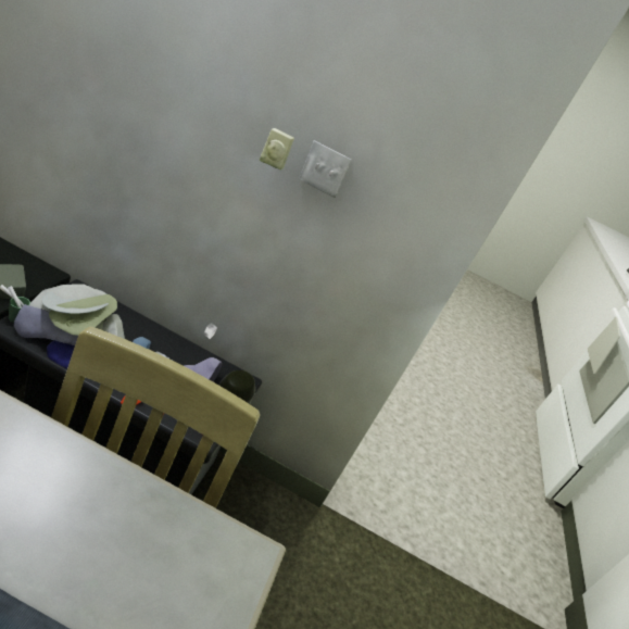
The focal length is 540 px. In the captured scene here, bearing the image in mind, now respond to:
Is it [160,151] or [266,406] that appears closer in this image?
[160,151]

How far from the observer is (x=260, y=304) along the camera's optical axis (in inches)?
72.11

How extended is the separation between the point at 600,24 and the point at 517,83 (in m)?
0.209

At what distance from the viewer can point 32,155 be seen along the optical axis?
1853 mm

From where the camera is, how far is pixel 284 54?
1.461 metres

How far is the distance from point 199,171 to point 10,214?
0.824 metres

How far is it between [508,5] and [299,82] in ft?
1.845

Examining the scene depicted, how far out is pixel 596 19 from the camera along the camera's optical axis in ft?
3.997

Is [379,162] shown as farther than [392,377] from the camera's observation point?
No

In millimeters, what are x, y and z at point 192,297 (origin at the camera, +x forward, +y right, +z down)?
(1903, -429, -62)

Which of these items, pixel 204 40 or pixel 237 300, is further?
pixel 237 300

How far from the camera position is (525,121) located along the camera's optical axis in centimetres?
135.3

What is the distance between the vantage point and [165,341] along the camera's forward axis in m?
1.887

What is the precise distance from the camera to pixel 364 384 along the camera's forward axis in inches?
72.50

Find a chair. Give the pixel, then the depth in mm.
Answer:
[201,411], 1145 mm

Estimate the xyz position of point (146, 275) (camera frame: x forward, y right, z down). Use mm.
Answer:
(1923, -601, -141)

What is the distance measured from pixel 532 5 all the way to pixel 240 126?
2.726 feet

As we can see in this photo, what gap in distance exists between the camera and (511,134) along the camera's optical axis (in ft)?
4.514
